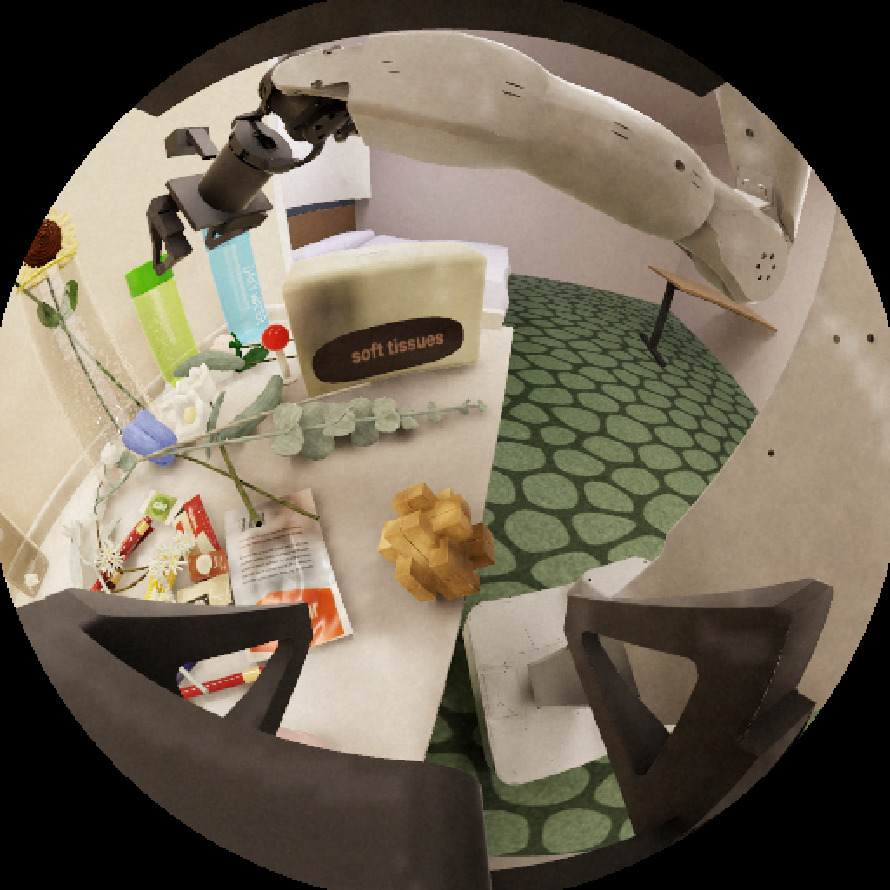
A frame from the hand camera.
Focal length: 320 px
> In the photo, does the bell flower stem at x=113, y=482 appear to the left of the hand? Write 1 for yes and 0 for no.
1
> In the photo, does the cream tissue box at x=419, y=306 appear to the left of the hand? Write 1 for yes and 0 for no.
1
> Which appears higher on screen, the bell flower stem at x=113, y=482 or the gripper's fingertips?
the bell flower stem at x=113, y=482
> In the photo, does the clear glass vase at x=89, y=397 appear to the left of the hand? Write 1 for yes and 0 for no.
1
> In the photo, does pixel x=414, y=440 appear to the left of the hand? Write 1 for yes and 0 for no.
1
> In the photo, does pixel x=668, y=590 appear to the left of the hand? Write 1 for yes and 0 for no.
0
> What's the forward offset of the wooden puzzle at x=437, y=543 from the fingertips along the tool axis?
5.2 centimetres
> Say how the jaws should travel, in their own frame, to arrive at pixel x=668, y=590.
18.9 centimetres right; 6.2 centimetres down; 11.0 centimetres forward
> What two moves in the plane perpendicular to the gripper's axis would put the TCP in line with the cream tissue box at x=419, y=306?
2.1 centimetres left; 18.8 centimetres up
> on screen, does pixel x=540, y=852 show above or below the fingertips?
below
